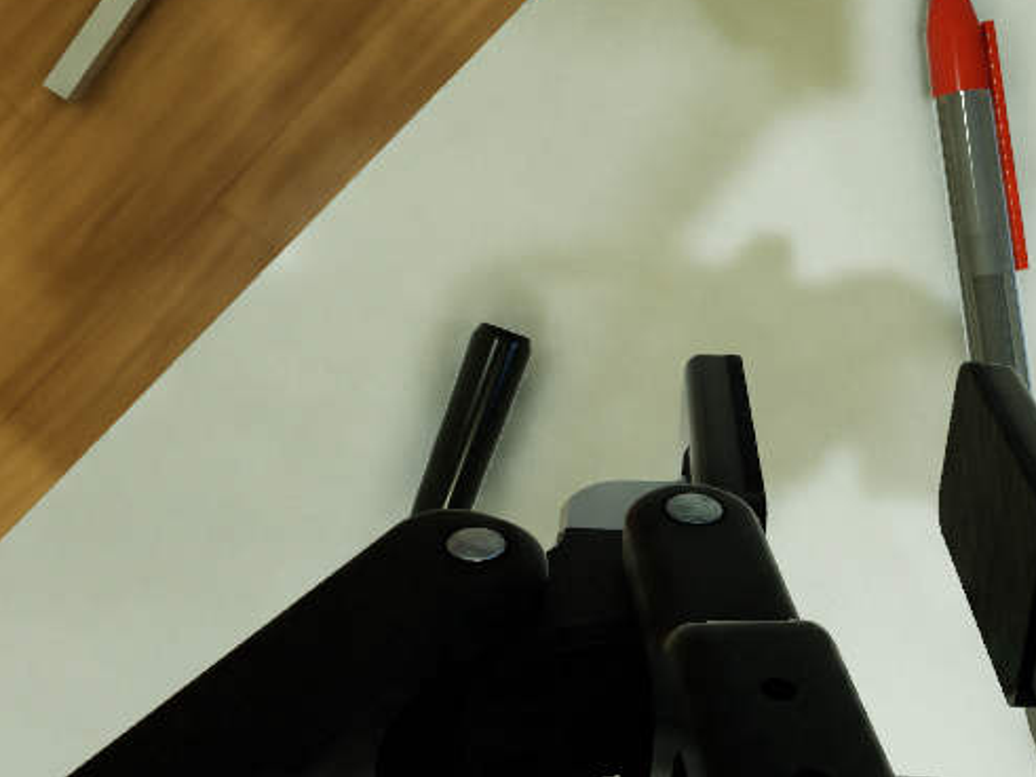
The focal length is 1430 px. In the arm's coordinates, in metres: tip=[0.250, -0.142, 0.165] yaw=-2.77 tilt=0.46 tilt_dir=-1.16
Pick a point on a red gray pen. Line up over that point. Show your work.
Red gray pen: pixel (963, 125)
Spot straight below the gripper: (768, 423)
Gap right in the picture ~ 0.030 m
Gap up in the picture ~ 0.053 m
Picture right, in the arm's axes = (cos(yaw), sin(yaw)) = (cos(-2.77), sin(-2.77)) = (-0.932, -0.363)
Picture up, in the arm's axes = (-sin(yaw), cos(yaw)) = (0.363, -0.932)
Move = gap right * picture right + gap up * picture up = 0.030 * (-0.932, -0.363) + 0.053 * (0.363, -0.932) = (-0.009, -0.060) m
Goal = tip + move = (0.250, -0.142) + (-0.009, -0.060) = (0.241, -0.202) m
Distance to move = sqrt((-0.009)**2 + (-0.060)**2) = 0.061 m
Lined up before the move (within 0.02 m)? 0.061 >= 0.02, so no
